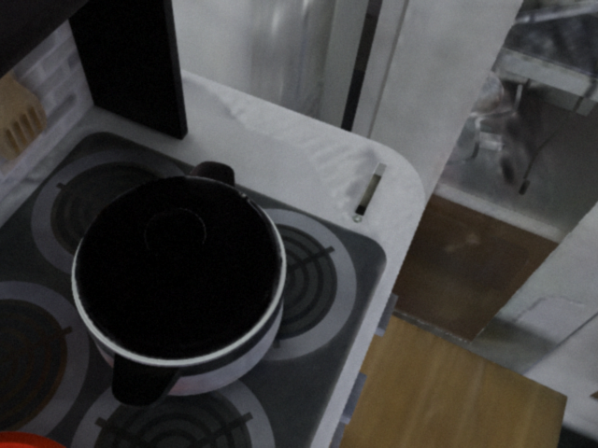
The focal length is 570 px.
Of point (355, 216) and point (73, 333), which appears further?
point (355, 216)

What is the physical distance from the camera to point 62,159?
43.5 centimetres

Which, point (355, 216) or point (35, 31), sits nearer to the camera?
point (35, 31)

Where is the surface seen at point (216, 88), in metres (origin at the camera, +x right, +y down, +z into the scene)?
(-0.072, -0.118, 0.490)

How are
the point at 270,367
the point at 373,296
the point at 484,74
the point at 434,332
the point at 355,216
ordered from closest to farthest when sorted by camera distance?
the point at 270,367, the point at 373,296, the point at 355,216, the point at 484,74, the point at 434,332

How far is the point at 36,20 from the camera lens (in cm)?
20.9

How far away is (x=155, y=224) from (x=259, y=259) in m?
0.059

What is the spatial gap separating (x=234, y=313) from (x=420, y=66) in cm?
50.2

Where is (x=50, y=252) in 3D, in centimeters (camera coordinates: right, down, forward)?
(-17.2, 2.0, 38.8)

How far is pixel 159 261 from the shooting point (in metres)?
0.301

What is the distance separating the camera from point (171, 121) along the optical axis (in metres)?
0.441

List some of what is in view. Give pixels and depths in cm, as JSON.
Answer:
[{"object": "wooden slotted utensil", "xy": [12, 133], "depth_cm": 37.8}, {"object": "pot", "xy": [154, 385], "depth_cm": 28.8}, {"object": "black lid", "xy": [219, 251], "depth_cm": 31.0}]

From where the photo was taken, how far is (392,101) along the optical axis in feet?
2.476

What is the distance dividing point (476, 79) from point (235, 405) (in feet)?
1.656

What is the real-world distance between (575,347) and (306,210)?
2.578 feet

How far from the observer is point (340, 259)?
40.2 cm

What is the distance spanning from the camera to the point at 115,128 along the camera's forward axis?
456mm

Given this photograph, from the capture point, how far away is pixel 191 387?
32.1cm
